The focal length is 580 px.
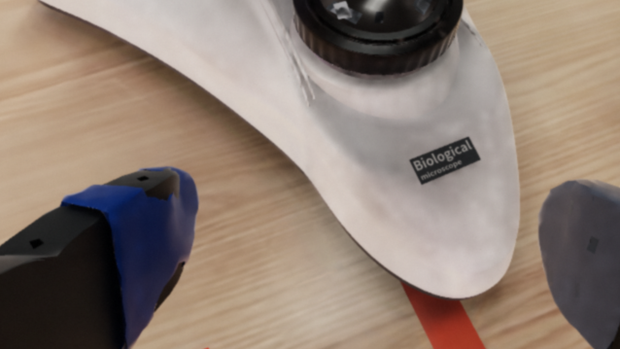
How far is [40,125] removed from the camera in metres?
0.296

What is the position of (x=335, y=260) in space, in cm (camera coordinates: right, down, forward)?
(1.1, 3.7, 25.6)

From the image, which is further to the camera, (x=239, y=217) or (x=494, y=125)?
(x=239, y=217)

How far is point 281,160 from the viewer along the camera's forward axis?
0.929ft

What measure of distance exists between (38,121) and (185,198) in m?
0.218

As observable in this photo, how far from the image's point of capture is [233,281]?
0.825 ft

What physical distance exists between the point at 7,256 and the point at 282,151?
0.192 metres

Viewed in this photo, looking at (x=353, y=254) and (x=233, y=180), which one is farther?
(x=233, y=180)

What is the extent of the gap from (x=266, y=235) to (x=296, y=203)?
2.1 centimetres

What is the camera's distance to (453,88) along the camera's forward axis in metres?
0.226

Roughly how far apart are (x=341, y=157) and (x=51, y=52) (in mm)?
199

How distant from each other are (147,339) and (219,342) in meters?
0.029

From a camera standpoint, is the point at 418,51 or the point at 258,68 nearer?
the point at 418,51

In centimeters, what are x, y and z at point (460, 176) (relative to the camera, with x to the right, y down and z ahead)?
(5.6, 0.1, 21.4)

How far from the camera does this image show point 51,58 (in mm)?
320

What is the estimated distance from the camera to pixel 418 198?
8.33 inches

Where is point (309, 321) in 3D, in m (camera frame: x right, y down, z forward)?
(0.000, 0.060, 0.242)

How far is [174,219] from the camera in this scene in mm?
106

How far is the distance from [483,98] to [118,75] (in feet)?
0.638

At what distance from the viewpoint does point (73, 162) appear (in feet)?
0.932

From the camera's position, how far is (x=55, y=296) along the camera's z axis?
3.33 inches

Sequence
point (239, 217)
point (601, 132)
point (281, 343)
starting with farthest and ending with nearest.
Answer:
point (601, 132) → point (239, 217) → point (281, 343)

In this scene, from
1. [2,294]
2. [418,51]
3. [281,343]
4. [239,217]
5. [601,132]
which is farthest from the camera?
[601,132]
